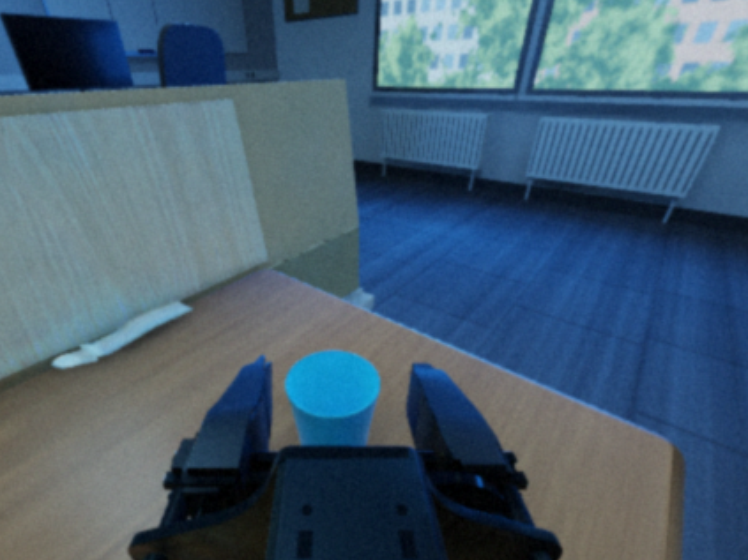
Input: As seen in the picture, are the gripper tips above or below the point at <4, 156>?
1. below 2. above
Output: 1
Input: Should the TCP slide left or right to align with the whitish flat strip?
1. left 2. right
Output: 1
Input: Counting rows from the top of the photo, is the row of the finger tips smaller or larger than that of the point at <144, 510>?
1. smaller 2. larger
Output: 1
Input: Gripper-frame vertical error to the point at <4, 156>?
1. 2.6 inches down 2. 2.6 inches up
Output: 2
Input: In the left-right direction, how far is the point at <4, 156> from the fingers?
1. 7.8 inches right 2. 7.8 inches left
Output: 2
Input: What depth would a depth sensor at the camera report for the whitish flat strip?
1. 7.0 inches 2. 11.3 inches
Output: 2
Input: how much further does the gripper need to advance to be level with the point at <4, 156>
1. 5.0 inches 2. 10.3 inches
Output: 1
